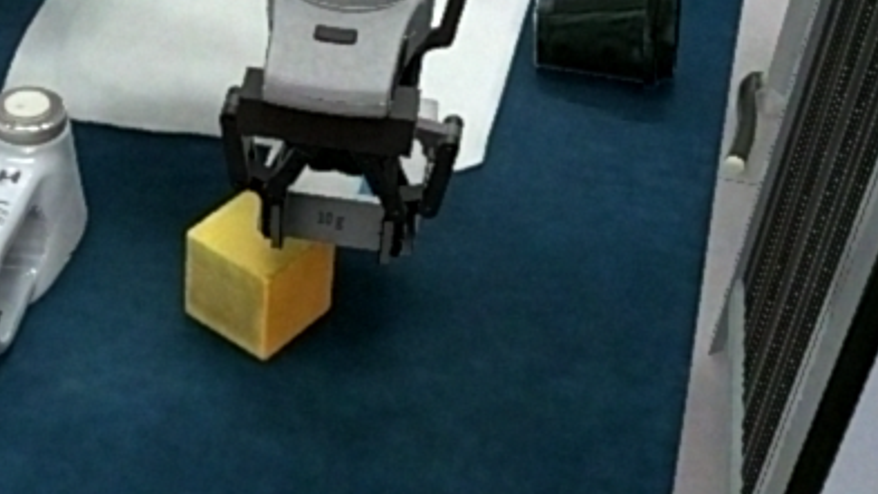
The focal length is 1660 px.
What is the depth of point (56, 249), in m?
1.14
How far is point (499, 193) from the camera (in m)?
1.22
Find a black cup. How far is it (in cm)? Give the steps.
Position in the image: (604, 30)
Edge pixels: (534, 21), (643, 29)
Size in the image = √((643 − 534)² + (29 − 21)²) = 109 px
Actual size ≈ 8.4 cm
Depth = focal length × actual size ÷ size in the image = 1660 × 8.4 ÷ 109 = 127.9 cm
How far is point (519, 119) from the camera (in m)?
1.28
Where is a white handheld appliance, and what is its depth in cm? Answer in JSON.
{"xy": [34, 231], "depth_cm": 112.4}
